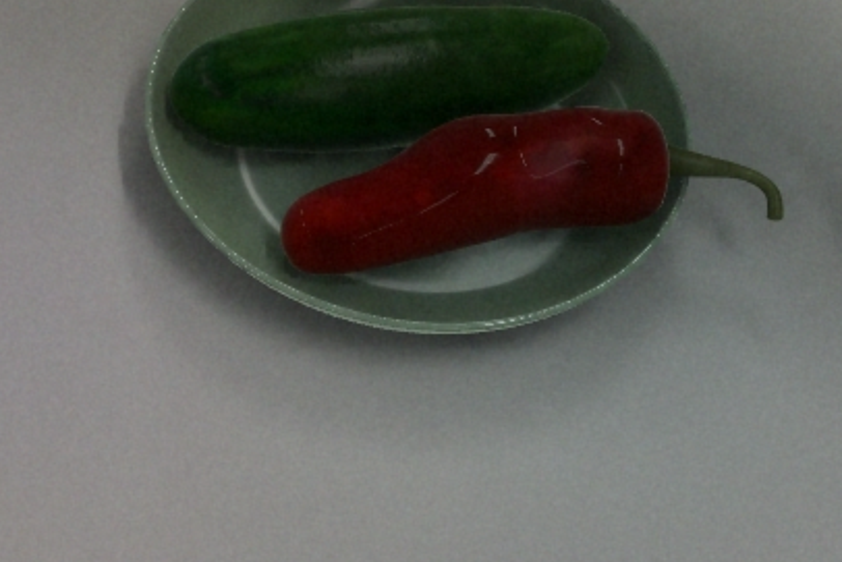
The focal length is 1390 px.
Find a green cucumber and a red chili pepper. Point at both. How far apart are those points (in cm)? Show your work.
Green cucumber: pixel (393, 102), depth: about 49.2 cm
Red chili pepper: pixel (552, 183), depth: about 47.4 cm
Gap across the image: about 6.4 cm
Depth gap = 49.2 - 47.4 = 1.8 cm
Straight-line distance = sqrt(gap across the image^2 + depth gap^2) = sqrt(6.4^2 + 1.8^2) = 6.6 cm
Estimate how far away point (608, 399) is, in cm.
47.0
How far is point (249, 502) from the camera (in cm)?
41.8
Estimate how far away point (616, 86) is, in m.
0.55
